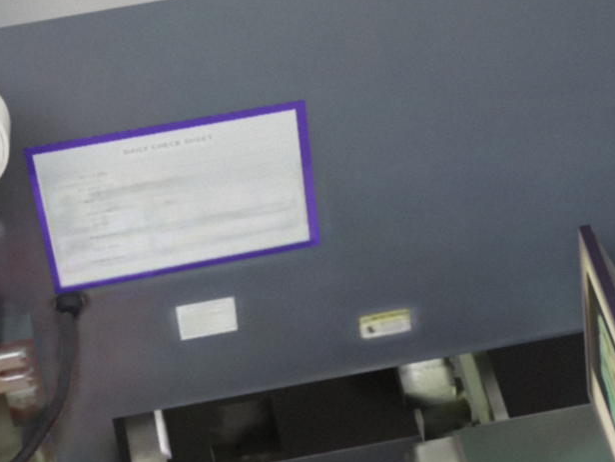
<question>Which has the larger distance to the camera, the surface at [405, 288] or the surface at [388, 371]? Reply in plain English.</question>
<answer>The more distant is the surface at [388, 371].</answer>
<question>If I drew a straight line from the surface at [354, 129] to the surface at [388, 371], how long would it be? Reply in plain English.</question>
<answer>1.29 m or so.</answer>
<question>How far does the camera sit from the surface at [586, 14]? Reply in plain English.</question>
<answer>The surface at [586, 14] sits about 2.60 m away.</answer>
<question>what depth is the surface at [354, 129] at
Reply in plain English.</question>
<answer>Close to 2.65 m.</answer>
<question>How far is the surface at [403, 51] from where the picture was taken? Reply in plain English.</question>
<answer>Close to 2.58 m.</answer>
<question>At what distance from the camera does the surface at [38, 297] appear? Reply in plain English.</question>
<answer>About 2.74 m from the camera.</answer>
<question>What distance is the surface at [130, 115] from the camera at? Reply in plain English.</question>
<answer>About 2.57 m.</answer>
